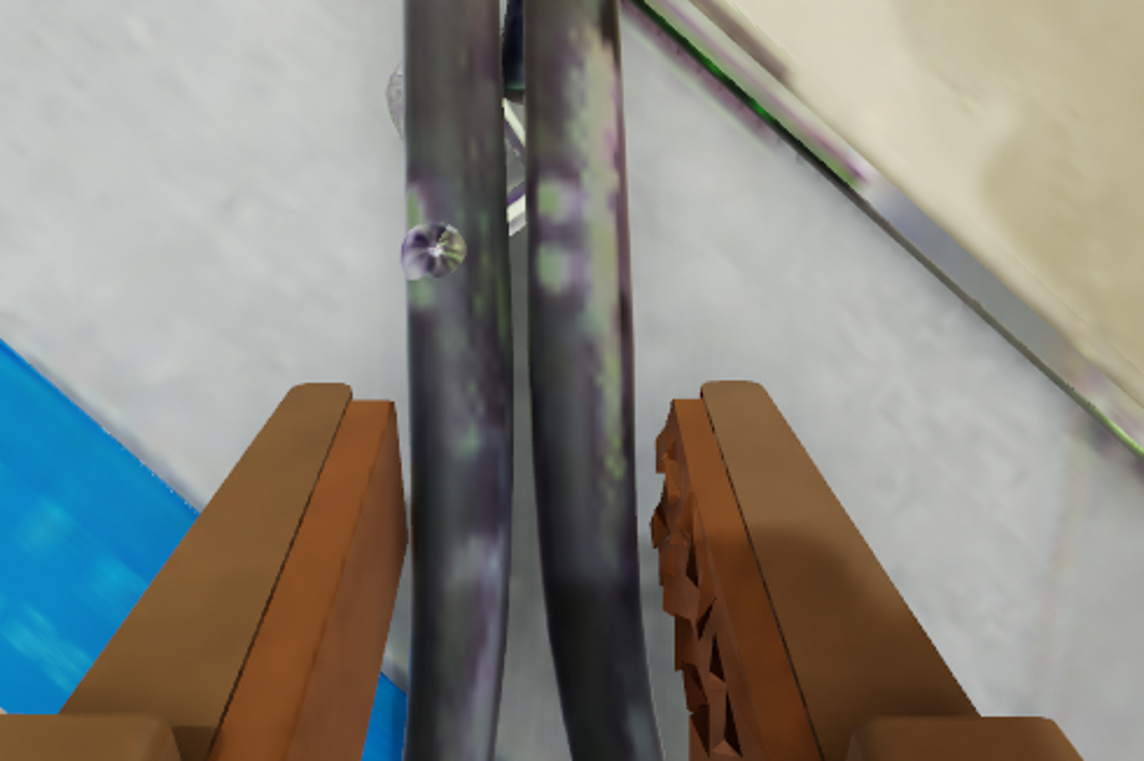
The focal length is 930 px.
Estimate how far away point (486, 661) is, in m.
0.066
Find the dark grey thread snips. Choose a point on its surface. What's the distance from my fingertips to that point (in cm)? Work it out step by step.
Where the fingertips would meet: pixel (526, 470), depth ≈ 6.7 cm
Dark grey thread snips: pixel (589, 285), depth ≈ 6.7 cm
Ahead = object depth − fingertip depth = 6.7 − 6.7 = 0.0 cm
Right of the fingertips ≈ 0.5 cm
Down from the fingertips ≈ -1.3 cm
Distance = √(ahead² + right² + down²) = √(0.0² + 0.5² + (-1.3)²) = 1.4 cm
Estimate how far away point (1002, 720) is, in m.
0.032
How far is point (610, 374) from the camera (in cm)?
6.6
